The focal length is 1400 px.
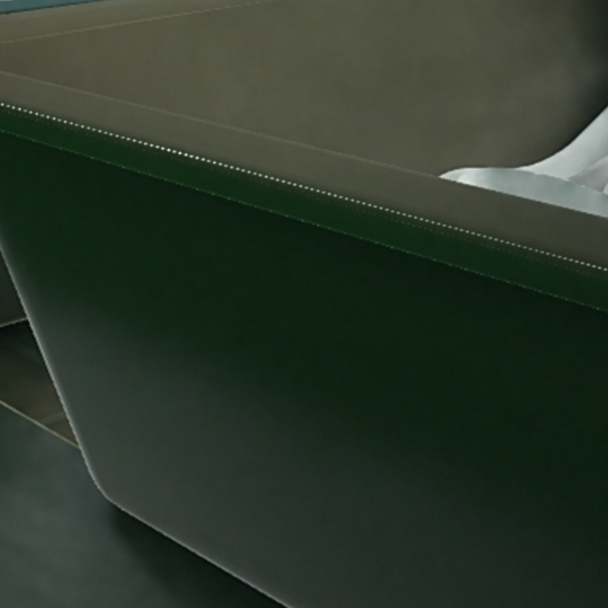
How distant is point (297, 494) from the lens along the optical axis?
20.9cm

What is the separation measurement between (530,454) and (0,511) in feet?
0.467

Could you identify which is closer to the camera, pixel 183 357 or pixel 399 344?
pixel 399 344

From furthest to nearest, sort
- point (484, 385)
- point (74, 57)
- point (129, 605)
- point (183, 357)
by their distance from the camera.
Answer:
point (74, 57) > point (129, 605) > point (183, 357) > point (484, 385)

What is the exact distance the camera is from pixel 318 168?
157 mm

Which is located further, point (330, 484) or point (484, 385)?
point (330, 484)

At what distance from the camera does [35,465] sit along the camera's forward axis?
0.292 m

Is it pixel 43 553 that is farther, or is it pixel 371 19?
pixel 371 19

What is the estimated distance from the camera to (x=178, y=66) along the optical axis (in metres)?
0.287

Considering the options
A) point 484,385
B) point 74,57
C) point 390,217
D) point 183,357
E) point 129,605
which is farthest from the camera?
point 74,57

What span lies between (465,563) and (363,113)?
0.519 ft

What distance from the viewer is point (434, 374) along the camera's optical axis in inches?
6.66

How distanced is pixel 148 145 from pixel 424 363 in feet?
0.142

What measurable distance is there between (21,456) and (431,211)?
17.7 cm

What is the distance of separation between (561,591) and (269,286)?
5.4cm

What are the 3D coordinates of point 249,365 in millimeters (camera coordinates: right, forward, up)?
(-8, 202, -9)

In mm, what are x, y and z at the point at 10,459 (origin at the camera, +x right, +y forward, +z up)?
(-61, 295, -32)

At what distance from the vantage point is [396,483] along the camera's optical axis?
0.187 metres

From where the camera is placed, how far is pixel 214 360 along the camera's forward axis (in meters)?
0.209

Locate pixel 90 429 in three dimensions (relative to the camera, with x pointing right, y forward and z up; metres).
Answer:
(-0.039, 0.256, -0.023)

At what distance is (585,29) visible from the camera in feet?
1.223

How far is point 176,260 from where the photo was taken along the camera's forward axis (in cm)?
20.3

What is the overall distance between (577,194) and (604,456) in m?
0.141
